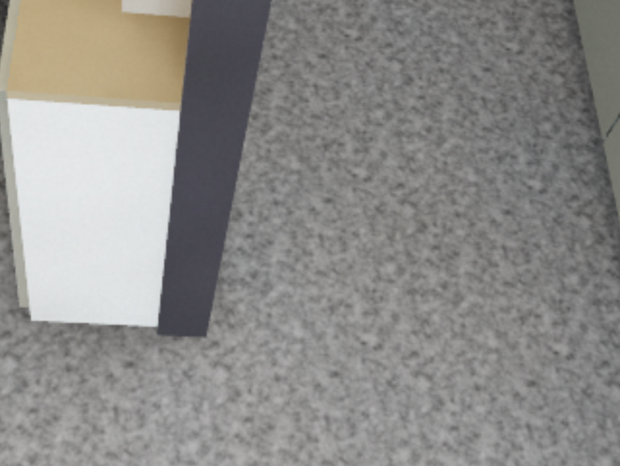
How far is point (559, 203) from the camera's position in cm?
154.0

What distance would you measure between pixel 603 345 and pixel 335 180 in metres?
0.40

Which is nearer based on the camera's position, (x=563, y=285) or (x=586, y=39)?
(x=563, y=285)

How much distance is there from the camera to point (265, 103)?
5.076 feet

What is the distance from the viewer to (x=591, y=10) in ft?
5.27

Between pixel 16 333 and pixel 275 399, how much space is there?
0.32m

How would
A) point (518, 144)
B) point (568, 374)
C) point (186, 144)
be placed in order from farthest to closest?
point (518, 144) → point (568, 374) → point (186, 144)

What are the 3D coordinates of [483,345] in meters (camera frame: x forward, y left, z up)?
(1.412, -0.217, -0.139)

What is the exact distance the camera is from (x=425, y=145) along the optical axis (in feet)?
5.10

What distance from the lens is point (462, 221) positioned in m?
1.50

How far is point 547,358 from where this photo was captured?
1417 mm

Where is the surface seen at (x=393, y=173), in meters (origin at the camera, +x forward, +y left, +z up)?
(1.522, -0.113, 0.082)

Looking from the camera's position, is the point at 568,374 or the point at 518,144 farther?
the point at 518,144

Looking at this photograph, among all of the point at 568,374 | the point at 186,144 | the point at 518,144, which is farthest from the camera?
the point at 518,144

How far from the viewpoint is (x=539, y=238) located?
4.941 ft

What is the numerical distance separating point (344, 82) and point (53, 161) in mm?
638

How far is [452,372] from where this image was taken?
138.6cm

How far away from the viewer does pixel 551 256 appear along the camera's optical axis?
58.86 inches

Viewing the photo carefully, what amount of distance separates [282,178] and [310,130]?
9.1 centimetres

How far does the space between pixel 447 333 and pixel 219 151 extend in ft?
1.68

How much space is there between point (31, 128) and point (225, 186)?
0.19 m

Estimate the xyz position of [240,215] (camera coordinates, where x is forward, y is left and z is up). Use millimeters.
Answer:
(1449, 90, 23)
